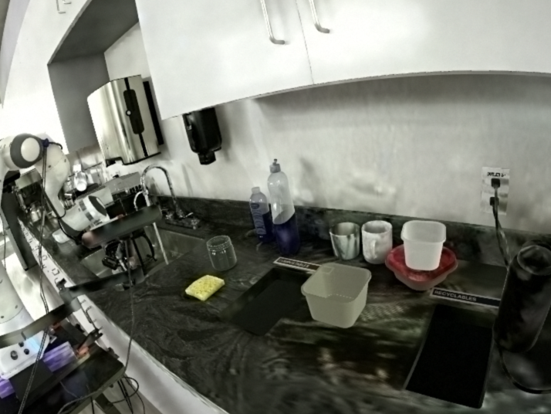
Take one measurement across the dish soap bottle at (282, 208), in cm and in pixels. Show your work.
Physical size ≈ 24.1 cm
Endpoints: (276, 173), (290, 254)
Size in pixels = √((290 − 276)² + (254 − 173)²) = 82 px
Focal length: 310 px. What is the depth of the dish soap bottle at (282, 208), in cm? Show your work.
Depth = focal length × physical size ÷ size in pixels = 310 × 24.1 ÷ 82 = 91.1 cm
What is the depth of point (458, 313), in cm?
54.2
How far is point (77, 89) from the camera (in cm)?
128.6
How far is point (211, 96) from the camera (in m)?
0.56
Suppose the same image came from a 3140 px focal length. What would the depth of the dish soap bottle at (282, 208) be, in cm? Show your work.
Depth = focal length × physical size ÷ size in pixels = 3140 × 24.1 ÷ 82 = 922.9 cm
